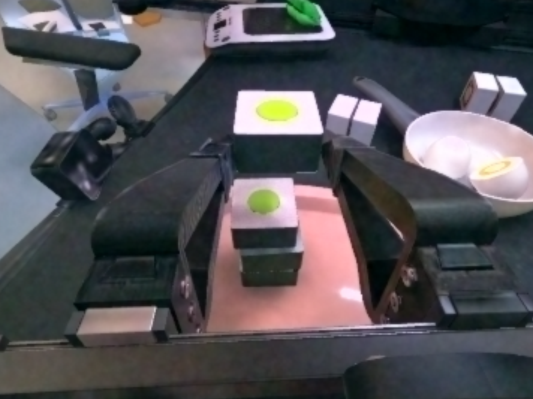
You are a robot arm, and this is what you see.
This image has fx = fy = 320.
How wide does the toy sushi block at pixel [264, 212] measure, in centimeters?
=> Approx. 3.7 cm.
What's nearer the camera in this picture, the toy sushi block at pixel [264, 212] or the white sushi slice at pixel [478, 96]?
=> The toy sushi block.
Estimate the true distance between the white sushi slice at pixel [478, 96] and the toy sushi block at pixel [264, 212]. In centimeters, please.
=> Approx. 29.5 cm.
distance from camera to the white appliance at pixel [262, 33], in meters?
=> Approx. 0.440 m.
